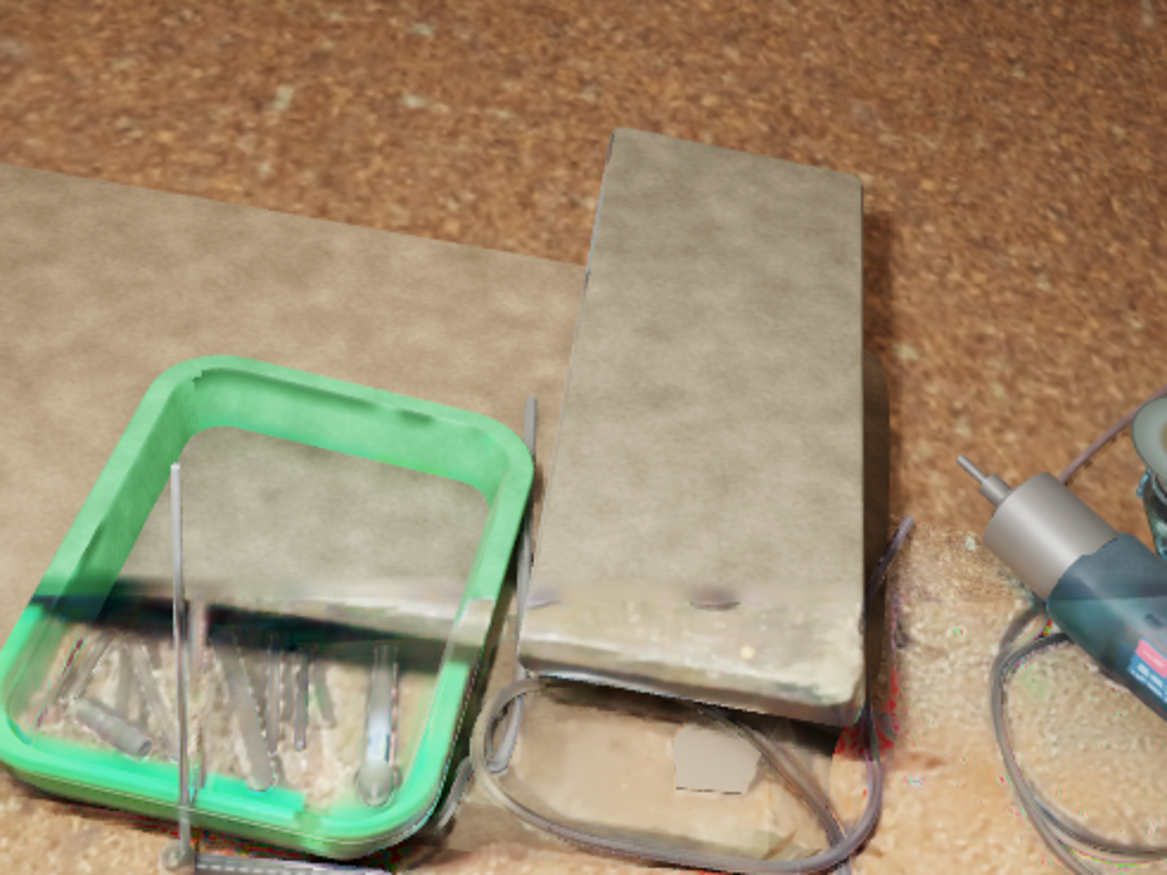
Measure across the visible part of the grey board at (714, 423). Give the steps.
Physical size ≈ 14.5 cm
Edges: (562, 396), (863, 450)
Size in pixels = √((863 − 562)² + (450 − 396)²) = 306 px
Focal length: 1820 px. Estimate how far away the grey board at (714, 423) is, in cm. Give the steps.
Depth = focal length × physical size / size in pixels = 1820 × 14.5 / 306 = 86.2 cm
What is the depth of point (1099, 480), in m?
1.087
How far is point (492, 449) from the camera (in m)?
0.901
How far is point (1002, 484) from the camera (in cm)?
100.3
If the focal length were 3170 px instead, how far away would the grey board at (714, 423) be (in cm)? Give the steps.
Depth = focal length × physical size / size in pixels = 3170 × 14.5 / 306 = 150.2 cm
